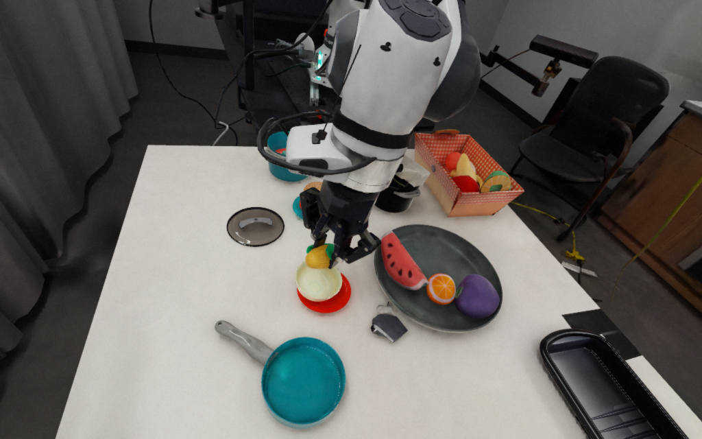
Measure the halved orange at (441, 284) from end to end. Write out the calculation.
Physical span ~ 5.5 cm
Edge pixels: (441, 273), (441, 304)
Apparent span = 304 - 273 = 31 px
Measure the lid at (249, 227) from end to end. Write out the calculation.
Physical span ~ 11.3 cm
Edge pixels: (226, 227), (284, 227)
Apparent span = 284 - 226 = 58 px
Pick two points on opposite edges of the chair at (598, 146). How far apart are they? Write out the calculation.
Physical span ~ 51.6 cm
Edge pixels: (562, 113), (626, 173)
Apparent span = sqrt((626 - 562)**2 + (173 - 113)**2) = 88 px
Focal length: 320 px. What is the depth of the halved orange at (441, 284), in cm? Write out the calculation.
Distance = focal length * physical span / apparent span = 320 * 5.5 / 31 = 56.8 cm
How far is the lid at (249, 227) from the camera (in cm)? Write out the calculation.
Distance = focal length * physical span / apparent span = 320 * 11.3 / 58 = 62.3 cm
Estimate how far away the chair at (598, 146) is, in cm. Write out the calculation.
Distance = focal length * physical span / apparent span = 320 * 51.6 / 88 = 187.6 cm
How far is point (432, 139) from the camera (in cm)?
91.2
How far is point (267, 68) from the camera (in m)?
1.198
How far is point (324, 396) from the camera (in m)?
0.450
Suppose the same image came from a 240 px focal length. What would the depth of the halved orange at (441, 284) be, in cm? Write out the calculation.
Distance = focal length * physical span / apparent span = 240 * 5.5 / 31 = 42.6 cm
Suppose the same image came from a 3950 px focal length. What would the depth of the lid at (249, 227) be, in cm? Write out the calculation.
Distance = focal length * physical span / apparent span = 3950 * 11.3 / 58 = 769.6 cm
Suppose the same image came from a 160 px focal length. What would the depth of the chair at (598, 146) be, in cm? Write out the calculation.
Distance = focal length * physical span / apparent span = 160 * 51.6 / 88 = 93.8 cm
